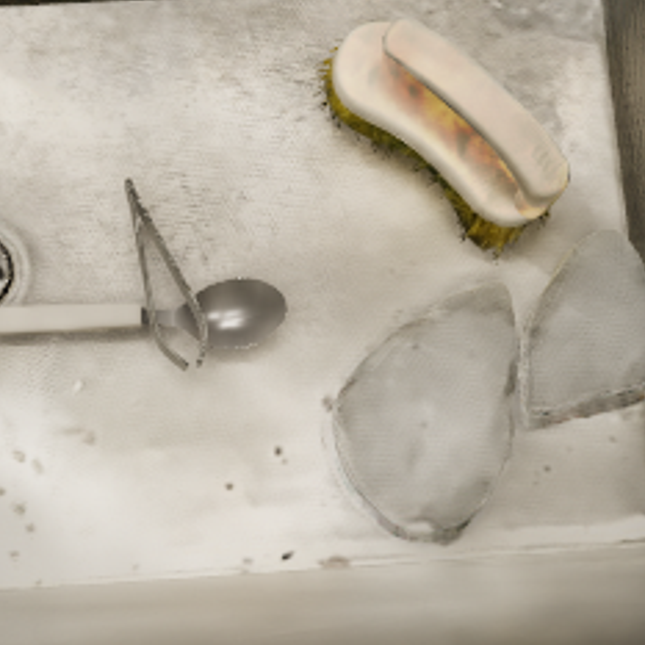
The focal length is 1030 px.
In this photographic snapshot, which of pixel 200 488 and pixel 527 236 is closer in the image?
pixel 200 488

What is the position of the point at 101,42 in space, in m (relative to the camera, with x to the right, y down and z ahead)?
(-0.130, -0.163, 0.599)

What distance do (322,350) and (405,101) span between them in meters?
0.143

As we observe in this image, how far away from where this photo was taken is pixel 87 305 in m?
0.558

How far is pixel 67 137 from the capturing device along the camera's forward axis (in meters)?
0.587

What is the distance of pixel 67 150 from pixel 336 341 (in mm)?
189

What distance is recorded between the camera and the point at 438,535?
1.894 ft

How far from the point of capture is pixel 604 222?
62.1 cm

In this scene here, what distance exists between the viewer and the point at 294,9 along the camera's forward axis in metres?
0.618

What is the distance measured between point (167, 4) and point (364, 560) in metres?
0.340

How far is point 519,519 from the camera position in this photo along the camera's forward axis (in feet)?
1.919

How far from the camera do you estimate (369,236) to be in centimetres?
60.1

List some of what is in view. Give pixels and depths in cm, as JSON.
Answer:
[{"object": "white scrub brush", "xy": [427, 78], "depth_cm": 53.9}, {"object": "white handled metal spoon", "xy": [134, 319], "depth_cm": 55.7}]

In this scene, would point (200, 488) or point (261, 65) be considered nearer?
point (200, 488)

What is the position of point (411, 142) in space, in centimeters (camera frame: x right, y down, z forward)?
(4.6, -9.6, 57.1)

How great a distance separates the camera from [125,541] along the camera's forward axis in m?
0.553

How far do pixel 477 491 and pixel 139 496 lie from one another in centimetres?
18.2
